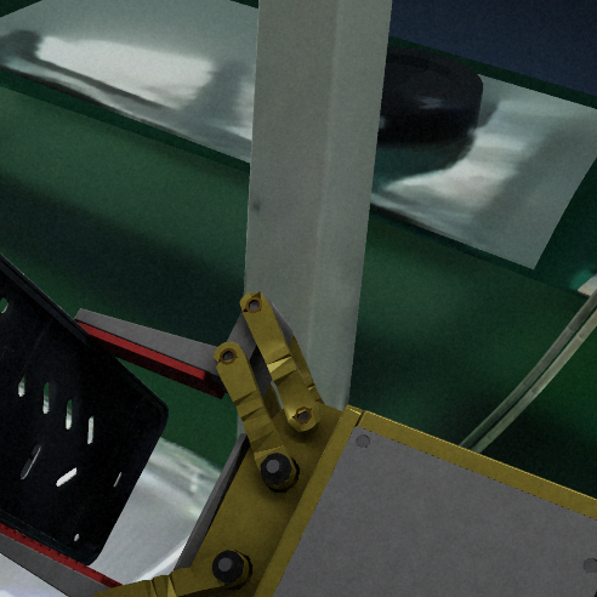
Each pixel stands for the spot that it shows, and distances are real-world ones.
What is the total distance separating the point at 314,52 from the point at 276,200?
0.076 meters

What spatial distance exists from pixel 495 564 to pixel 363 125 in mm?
278

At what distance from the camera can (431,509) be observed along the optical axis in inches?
16.29

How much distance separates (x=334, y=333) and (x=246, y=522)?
250mm

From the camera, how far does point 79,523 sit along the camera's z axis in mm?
524

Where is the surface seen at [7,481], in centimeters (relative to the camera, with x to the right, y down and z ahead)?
(-10.4, 6.5, 47.9)

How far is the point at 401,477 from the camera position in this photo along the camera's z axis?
0.420m

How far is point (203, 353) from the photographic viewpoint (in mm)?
467

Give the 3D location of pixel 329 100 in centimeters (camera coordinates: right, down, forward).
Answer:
(1.3, -8.5, 60.1)

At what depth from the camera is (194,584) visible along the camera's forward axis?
1.408 feet

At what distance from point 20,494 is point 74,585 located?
0.184ft

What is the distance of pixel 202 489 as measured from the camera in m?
0.815

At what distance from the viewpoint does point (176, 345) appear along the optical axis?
1.546ft

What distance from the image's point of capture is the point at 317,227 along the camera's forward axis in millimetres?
632

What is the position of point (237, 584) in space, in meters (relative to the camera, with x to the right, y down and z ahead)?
(-0.019, 0.091, 0.429)

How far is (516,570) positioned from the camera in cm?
39.9
